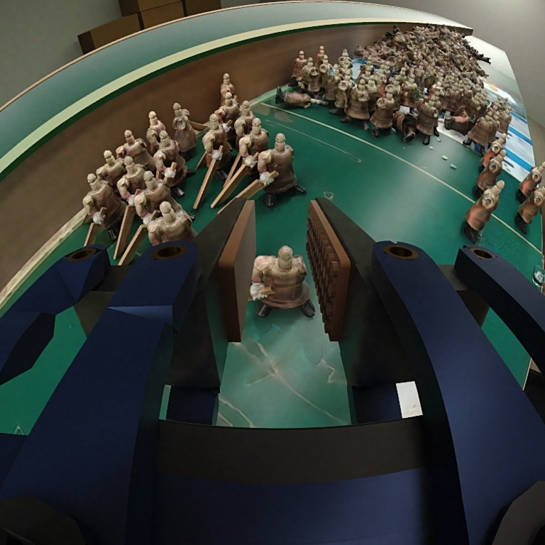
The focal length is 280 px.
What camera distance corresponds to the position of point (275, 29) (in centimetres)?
29.6

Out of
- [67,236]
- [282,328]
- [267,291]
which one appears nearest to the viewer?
[267,291]

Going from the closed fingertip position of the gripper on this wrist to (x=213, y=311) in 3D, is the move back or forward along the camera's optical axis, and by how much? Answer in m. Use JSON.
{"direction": "back", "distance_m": 0.054}

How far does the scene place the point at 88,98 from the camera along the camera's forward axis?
191 millimetres

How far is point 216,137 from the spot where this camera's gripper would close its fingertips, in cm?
15.5

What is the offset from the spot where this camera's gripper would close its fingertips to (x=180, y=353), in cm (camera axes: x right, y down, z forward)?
(-1.9, 3.1, -5.5)

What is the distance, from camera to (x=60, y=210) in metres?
0.22

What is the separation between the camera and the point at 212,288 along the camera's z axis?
47mm

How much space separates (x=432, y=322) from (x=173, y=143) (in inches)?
9.34

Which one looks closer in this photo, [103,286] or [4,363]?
[4,363]

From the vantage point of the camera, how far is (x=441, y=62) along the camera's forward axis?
437mm

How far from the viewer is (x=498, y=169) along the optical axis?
0.655 feet

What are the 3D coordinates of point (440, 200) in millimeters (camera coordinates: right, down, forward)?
(164, -70, 232)

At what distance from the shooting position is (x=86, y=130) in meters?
0.19

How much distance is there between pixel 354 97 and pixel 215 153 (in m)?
0.18

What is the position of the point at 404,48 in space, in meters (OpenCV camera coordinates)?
(0.287, -0.485, 0.417)

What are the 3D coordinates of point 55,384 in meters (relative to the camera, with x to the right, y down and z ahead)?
(-0.158, 0.082, 0.149)

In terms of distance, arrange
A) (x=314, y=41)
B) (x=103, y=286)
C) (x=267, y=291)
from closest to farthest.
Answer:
(x=103, y=286)
(x=267, y=291)
(x=314, y=41)

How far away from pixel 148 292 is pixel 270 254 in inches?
6.76

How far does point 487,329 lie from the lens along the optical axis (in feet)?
0.54

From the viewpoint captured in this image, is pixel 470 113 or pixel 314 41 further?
pixel 314 41

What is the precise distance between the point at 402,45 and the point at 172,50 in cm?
48.0

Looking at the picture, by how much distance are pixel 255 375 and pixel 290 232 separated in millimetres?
109

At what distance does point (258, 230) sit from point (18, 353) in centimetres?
19.7

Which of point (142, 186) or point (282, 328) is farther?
point (142, 186)

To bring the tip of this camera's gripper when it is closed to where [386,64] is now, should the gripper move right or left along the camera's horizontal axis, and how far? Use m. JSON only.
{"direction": "right", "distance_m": 0.160}

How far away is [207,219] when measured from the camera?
22.1cm
